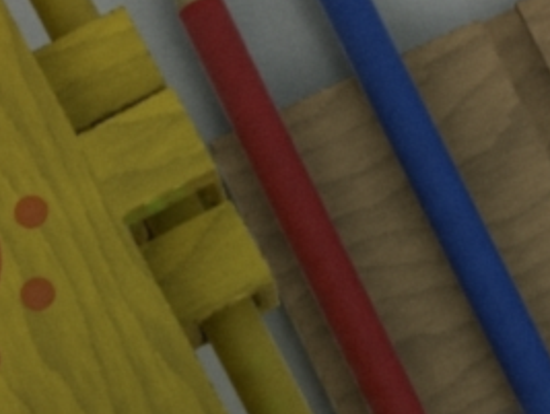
Q1. I'd like to know the distance between the red pencil at (361, 328) and the spot at (279, 7).
A) 0.067m
B) 0.044m
A1. A

Q2. I'd like to know the distance between the blue pencil at (487, 293) and the spot at (375, 106).
A) 0.027m
B) 0.056m
C) 0.039m
A2. C

Q3. I'd like to know the distance between the spot at (163, 186) and the spot at (466, 163).
A) 0.069m
B) 0.107m
C) 0.045m
A3. B

Q4. I'd like to know the distance between the spot at (174, 283) and the spot at (145, 194).
A) 0.014m
B) 0.025m
A4. A

Q5. Is the separation between the spot at (52, 307) and the camera under 0.2m?
A) No
B) Yes
A5. A

Q6. Tell me the distance from the camera to the red pencil at (361, 328).
A) 1.221m
B) 0.592m
A6. B

Q7. depth of the blue pencil at (487, 293)
A) 2.577m
B) 0.593m
C) 0.284m
D) 1.236m
A7. B

Q8. What is the distance between the camera and the spot at (279, 7)?
A) 0.627m
B) 0.234m
C) 0.383m
A8. A

